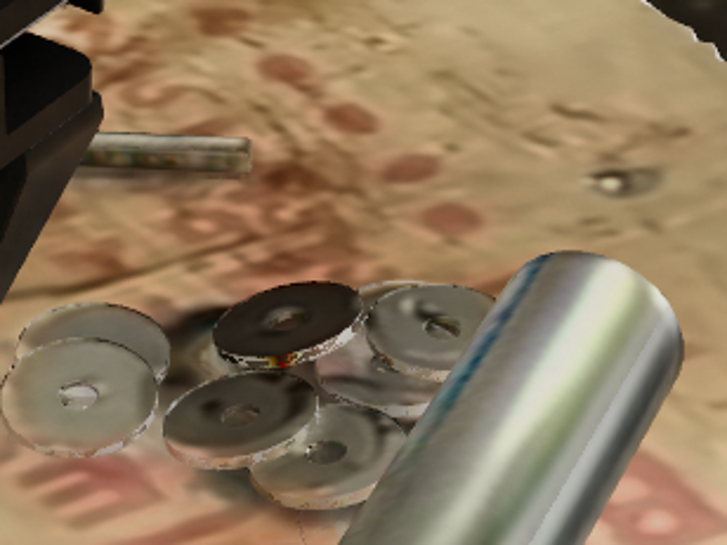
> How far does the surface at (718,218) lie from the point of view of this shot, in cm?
Along the camera's viewing axis, the surface at (718,218) is 64.7 cm out.
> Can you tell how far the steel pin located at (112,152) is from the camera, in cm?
The estimated depth of the steel pin located at (112,152) from the camera is 65.4 cm.
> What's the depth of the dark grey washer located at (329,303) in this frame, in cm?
The range from the camera to the dark grey washer located at (329,303) is 61.3 cm.
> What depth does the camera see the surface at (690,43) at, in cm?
The range from the camera to the surface at (690,43) is 70.0 cm.
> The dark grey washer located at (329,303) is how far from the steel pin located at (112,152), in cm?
Straight-line distance, the steel pin located at (112,152) to the dark grey washer located at (329,303): 6.7 cm.
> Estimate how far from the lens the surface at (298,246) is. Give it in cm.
From the viewpoint of this photo, the surface at (298,246) is 64.0 cm away.
